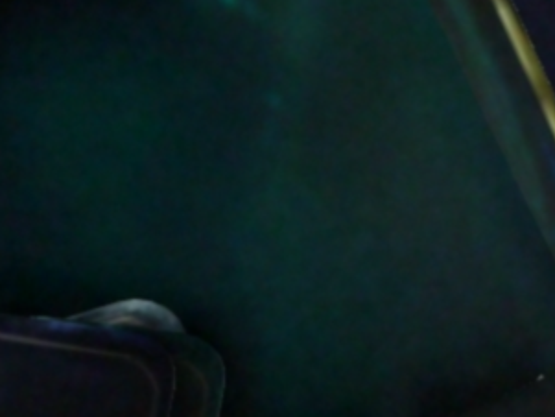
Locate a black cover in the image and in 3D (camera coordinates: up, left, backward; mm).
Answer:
(30, 386), at (-33, 46, -180)

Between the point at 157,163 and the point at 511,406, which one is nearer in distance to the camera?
the point at 157,163

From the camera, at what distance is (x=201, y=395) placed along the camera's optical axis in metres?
0.189

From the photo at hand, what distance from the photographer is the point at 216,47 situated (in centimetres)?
17.0

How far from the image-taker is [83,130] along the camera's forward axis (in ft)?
0.572

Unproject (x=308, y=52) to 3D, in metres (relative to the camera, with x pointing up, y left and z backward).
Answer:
(0.028, -0.005, -0.172)

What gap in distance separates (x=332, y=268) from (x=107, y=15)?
0.065m

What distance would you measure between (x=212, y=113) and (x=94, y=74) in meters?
0.022

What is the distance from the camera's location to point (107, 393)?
182 millimetres

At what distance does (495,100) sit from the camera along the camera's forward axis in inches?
7.07

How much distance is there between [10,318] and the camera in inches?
6.96

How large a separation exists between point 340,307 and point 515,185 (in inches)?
1.61

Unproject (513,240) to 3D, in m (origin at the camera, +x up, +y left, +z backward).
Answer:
(-0.006, -0.045, -0.192)

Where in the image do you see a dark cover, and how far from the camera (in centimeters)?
(194, 360), 18.6 centimeters

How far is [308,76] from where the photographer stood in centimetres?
17.4

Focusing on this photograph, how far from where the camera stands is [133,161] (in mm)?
178

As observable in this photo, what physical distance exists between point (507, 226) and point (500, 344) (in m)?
0.026
